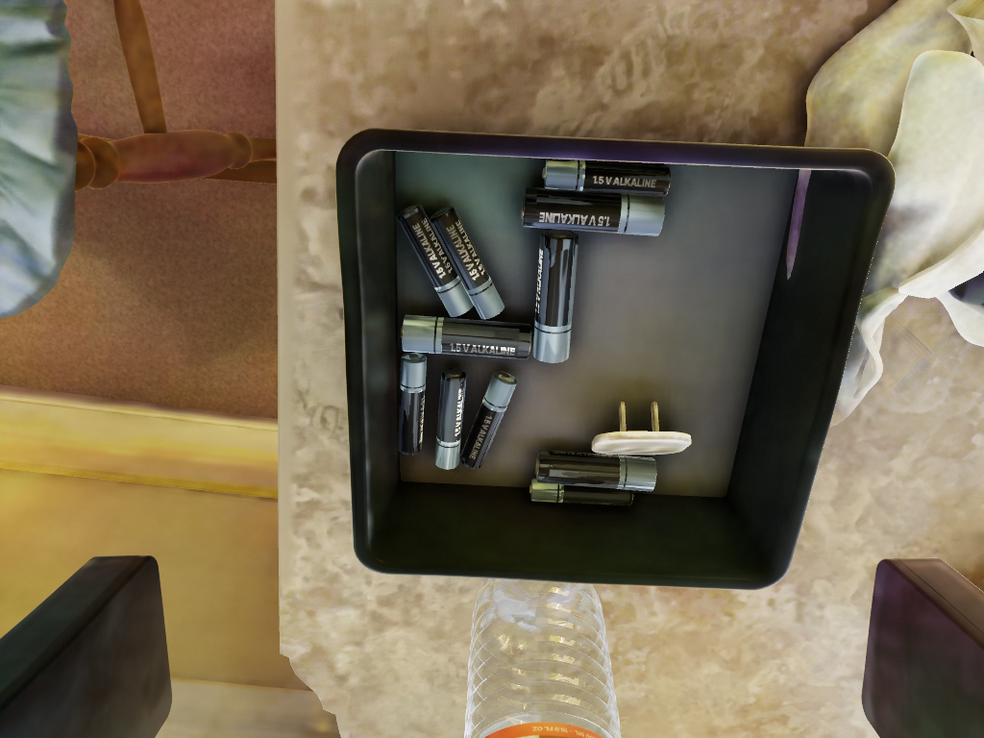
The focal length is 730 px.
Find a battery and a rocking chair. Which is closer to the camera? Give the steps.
Battery: pixel (554, 213), depth: about 25.6 cm
Rocking chair: pixel (167, 163), depth: about 55.5 cm
Compare the depths: 25.6 < 55.5
Closer: battery
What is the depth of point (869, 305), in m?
0.246
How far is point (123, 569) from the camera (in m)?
0.081
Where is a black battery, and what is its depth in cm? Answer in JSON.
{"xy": [563, 244], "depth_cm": 26.1}
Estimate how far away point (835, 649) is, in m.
0.371
